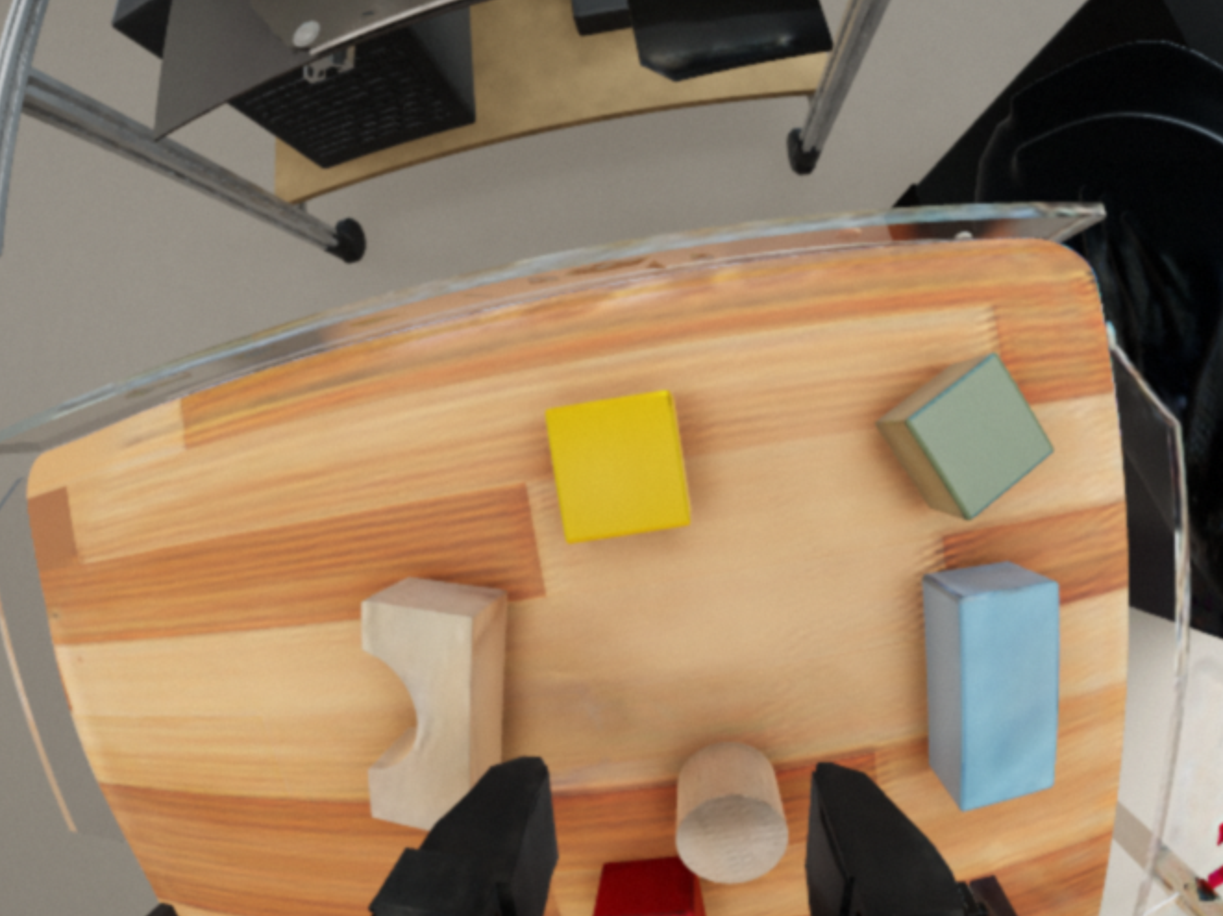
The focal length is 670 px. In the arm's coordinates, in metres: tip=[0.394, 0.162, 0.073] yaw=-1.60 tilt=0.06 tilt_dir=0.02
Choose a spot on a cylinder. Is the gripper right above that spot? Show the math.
Cylinder: pixel (716, 807)
Where the gripper would land: (684, 710)
Offset right in the picture ~ 0.008 m
Offset up in the picture ~ -0.013 m
Picture right, in the arm's axes = (cos(yaw), sin(yaw)) = (cos(-1.60), sin(-1.60)) = (-0.029, -1.000)
Picture up, in the arm's axes = (-sin(yaw), cos(yaw)) = (1.000, -0.029)
Move = offset right * picture right + offset up * picture up = 0.008 * (-0.029, -1.000) + (-0.013) * (1.000, -0.029) = (-0.013, -0.008) m
Target = tip + move = (0.394, 0.162) + (-0.013, -0.008) = (0.381, 0.154) m
Distance to move = sqrt((-0.013)**2 + (-0.008)**2) = 0.015 m
Lined up (within 0.02 m)? 0.015 < 0.02, so yes
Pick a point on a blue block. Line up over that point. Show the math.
Blue block: pixel (1003, 652)
Where the gripper would land: (684, 710)
Offset right in the picture ~ 0.078 m
Offset up in the picture ~ 0.024 m
Picture right, in the arm's axes = (cos(yaw), sin(yaw)) = (cos(-1.60), sin(-1.60)) = (-0.029, -1.000)
Picture up, in the arm's axes = (-sin(yaw), cos(yaw)) = (1.000, -0.029)
Move = offset right * picture right + offset up * picture up = 0.078 * (-0.029, -1.000) + 0.024 * (1.000, -0.029) = (0.022, -0.079) m
Target = tip + move = (0.394, 0.162) + (0.022, -0.079) = (0.416, 0.083) m
Distance to move = sqrt(0.022**2 + (-0.079)**2) = 0.082 m
Lined up already (within 0.02 m)? 0.082 >= 0.02, so no
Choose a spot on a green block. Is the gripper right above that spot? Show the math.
Green block: pixel (985, 435)
Where the gripper would land: (684, 710)
Offset right in the picture ~ 0.070 m
Offset up in the picture ~ 0.076 m
Picture right, in the arm's axes = (cos(yaw), sin(yaw)) = (cos(-1.60), sin(-1.60)) = (-0.029, -1.000)
Picture up, in the arm's axes = (-sin(yaw), cos(yaw)) = (1.000, -0.029)
Move = offset right * picture right + offset up * picture up = 0.070 * (-0.029, -1.000) + 0.076 * (1.000, -0.029) = (0.074, -0.072) m
Target = tip + move = (0.394, 0.162) + (0.074, -0.072) = (0.468, 0.090) m
Distance to move = sqrt(0.074**2 + (-0.072)**2) = 0.103 m
Lined up (within 0.02 m)? 0.103 >= 0.02, so no
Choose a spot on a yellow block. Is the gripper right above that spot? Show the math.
Yellow block: pixel (592, 452)
Where the gripper would land: (684, 710)
Offset right in the picture ~ -0.019 m
Offset up in the picture ~ 0.072 m
Picture right, in the arm's axes = (cos(yaw), sin(yaw)) = (cos(-1.60), sin(-1.60)) = (-0.029, -1.000)
Picture up, in the arm's axes = (-sin(yaw), cos(yaw)) = (1.000, -0.029)
Move = offset right * picture right + offset up * picture up = -0.019 * (-0.029, -1.000) + 0.072 * (1.000, -0.029) = (0.073, 0.017) m
Target = tip + move = (0.394, 0.162) + (0.073, 0.017) = (0.467, 0.179) m
Distance to move = sqrt(0.073**2 + 0.017**2) = 0.075 m
Lined up (within 0.02 m)? 0.075 >= 0.02, so no
